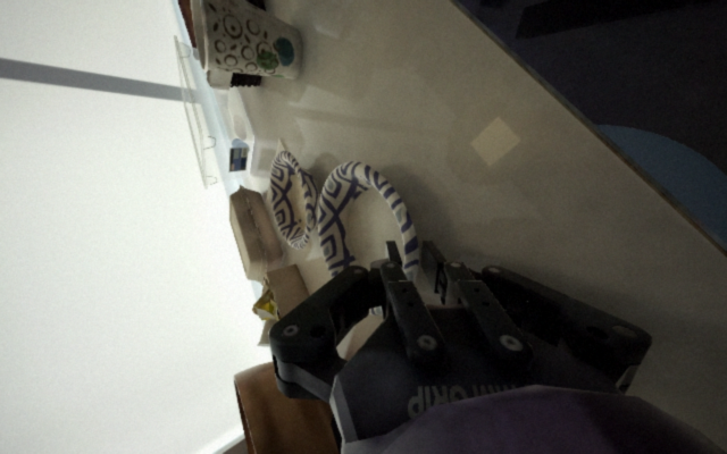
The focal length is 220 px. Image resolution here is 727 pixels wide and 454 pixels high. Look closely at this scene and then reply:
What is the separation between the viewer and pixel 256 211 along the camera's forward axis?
530mm

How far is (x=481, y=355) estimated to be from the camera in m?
0.070

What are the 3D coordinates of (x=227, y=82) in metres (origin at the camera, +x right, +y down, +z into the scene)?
(-0.251, -0.268, 0.408)

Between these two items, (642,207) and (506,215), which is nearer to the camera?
(642,207)

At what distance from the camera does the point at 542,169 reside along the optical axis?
0.401ft

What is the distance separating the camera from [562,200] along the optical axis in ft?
0.386

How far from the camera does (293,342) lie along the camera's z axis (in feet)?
0.242

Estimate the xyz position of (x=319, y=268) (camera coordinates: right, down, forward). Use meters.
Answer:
(-0.075, 0.071, 0.376)

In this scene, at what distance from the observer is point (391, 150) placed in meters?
0.206

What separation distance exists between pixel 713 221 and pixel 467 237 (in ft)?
1.191

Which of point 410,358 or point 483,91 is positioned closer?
point 410,358

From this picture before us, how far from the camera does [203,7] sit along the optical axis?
22.0 cm

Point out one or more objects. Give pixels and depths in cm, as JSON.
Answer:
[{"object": "white patterned paper cup", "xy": [244, 41], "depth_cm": 25.3}, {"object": "takeaway container", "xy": [265, 245], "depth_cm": 48.5}, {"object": "patterned paper bowl", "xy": [301, 194], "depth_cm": 37.5}, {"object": "clear plastic bin", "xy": [223, 117], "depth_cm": 51.2}]

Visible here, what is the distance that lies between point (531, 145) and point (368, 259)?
182 mm

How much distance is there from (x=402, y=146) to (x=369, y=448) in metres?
0.193

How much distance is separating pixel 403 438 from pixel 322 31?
35.0cm

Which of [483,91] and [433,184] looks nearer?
[483,91]

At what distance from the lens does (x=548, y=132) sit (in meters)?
0.118
